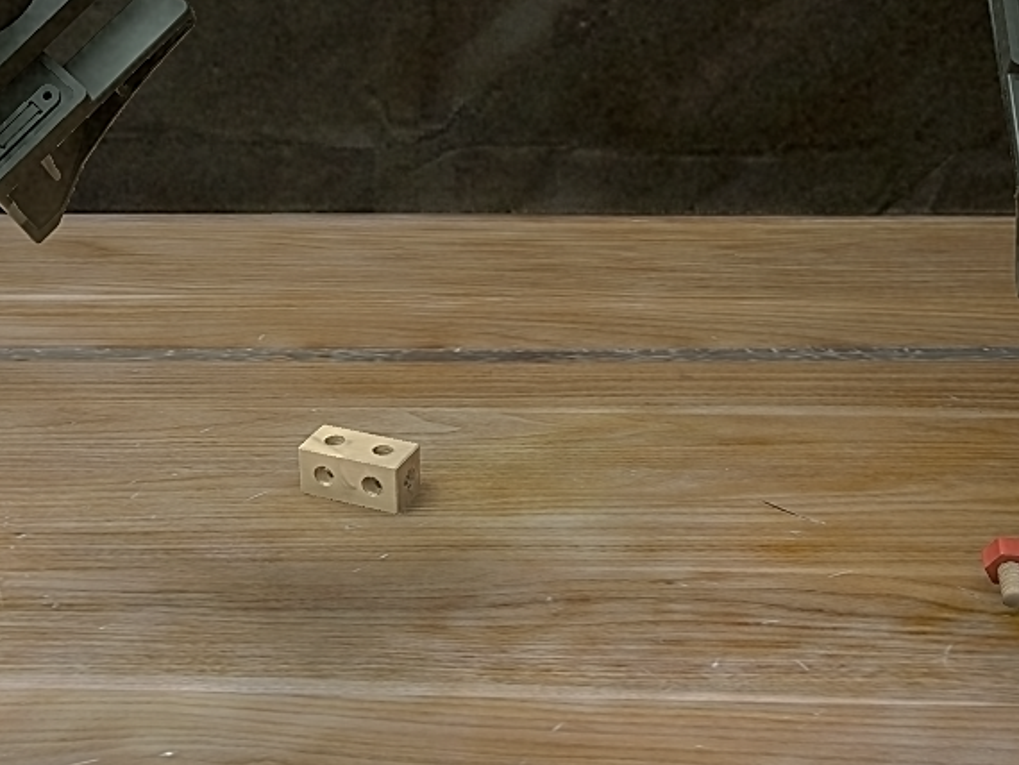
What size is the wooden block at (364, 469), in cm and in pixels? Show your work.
Real span ~ 6.8 cm
Opposite edges: (298, 456), (419, 481)
Apparent span = sqrt((419 - 298)**2 + (481 - 456)**2) = 124 px
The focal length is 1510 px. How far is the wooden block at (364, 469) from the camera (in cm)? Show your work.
Depth = focal length * real span / apparent span = 1510 * 6.8 / 124 = 82.8 cm
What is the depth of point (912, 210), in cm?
124.7
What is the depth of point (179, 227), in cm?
121.0
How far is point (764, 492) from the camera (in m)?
0.847
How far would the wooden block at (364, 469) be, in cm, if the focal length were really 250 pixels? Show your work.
Depth = focal length * real span / apparent span = 250 * 6.8 / 124 = 13.7 cm
